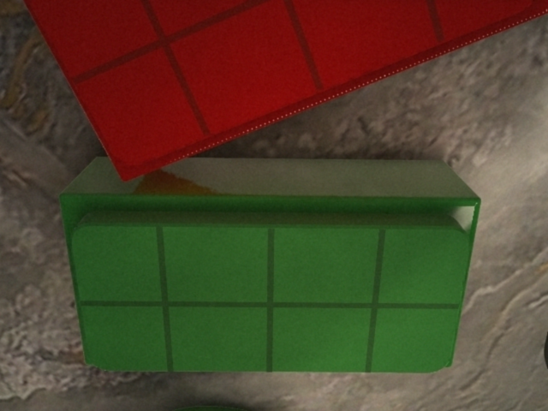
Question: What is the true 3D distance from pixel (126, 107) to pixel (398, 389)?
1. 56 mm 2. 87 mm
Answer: 2. 87 mm

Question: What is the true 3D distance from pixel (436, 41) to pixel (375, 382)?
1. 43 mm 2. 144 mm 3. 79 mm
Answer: 3. 79 mm

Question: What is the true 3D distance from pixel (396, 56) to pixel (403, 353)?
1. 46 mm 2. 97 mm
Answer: 1. 46 mm

